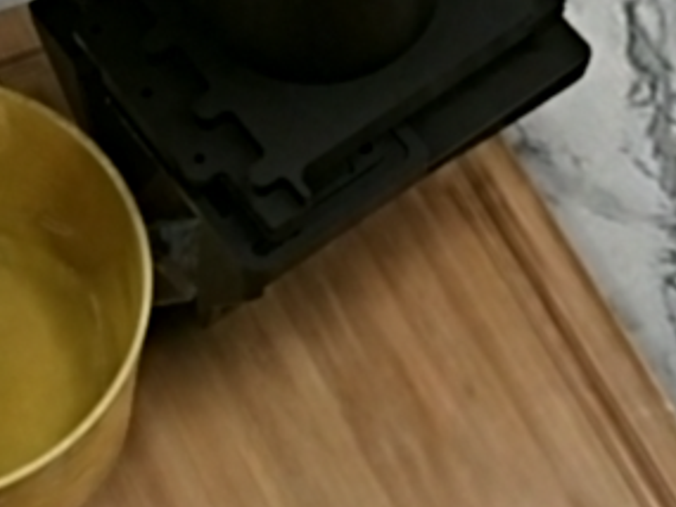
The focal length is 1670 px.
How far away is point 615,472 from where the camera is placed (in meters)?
0.462

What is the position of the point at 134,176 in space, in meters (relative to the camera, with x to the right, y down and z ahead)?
(-0.055, -0.021, 0.452)

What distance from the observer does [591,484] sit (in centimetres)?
46.0

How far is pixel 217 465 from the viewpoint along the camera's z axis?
452 millimetres

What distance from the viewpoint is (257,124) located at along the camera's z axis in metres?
0.359

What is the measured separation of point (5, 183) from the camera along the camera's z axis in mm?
434

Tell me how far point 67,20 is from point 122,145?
49 mm

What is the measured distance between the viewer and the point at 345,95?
1.188ft

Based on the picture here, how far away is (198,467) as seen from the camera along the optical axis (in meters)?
0.451

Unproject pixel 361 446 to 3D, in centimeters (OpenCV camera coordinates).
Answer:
(0.6, 5.3, 45.8)

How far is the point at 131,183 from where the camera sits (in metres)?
0.454

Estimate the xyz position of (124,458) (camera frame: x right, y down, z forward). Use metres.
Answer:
(-0.058, 0.056, 0.450)

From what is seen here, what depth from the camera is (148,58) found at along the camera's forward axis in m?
0.366
